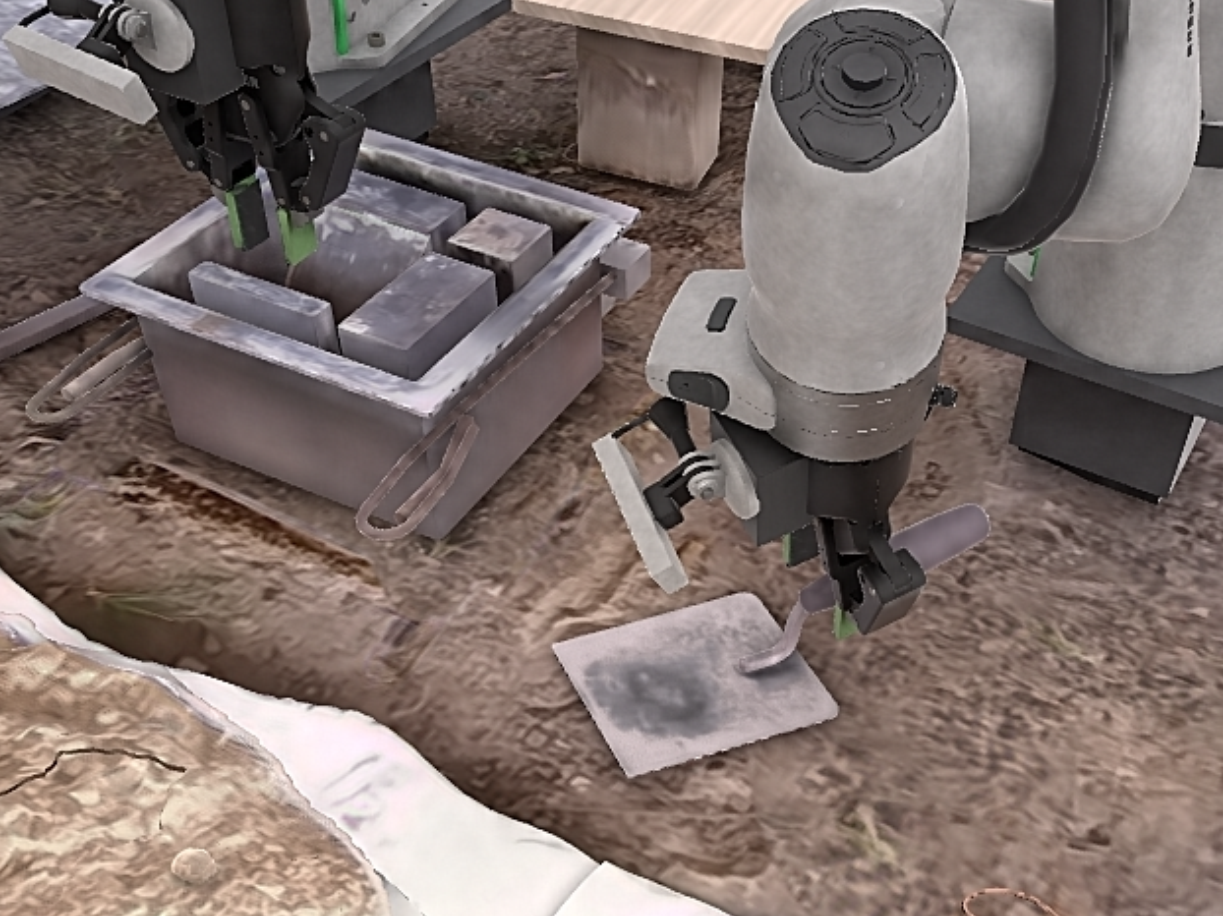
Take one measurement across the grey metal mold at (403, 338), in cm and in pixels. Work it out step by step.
Real size ~ 28.0 cm
Endpoints: (138, 245), (573, 398)
Apparent size = sqrt((573 - 138)**2 + (398 - 245)**2) = 461 px
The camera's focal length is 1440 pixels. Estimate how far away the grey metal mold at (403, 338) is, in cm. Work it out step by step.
Depth = focal length * real size / apparent size = 1440 * 28.0 / 461 = 87.5 cm
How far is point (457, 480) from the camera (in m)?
0.882
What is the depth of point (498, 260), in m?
0.903
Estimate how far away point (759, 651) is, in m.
0.849
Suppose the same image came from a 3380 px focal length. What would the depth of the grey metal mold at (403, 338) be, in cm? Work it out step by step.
Depth = focal length * real size / apparent size = 3380 * 28.0 / 461 = 205.3 cm
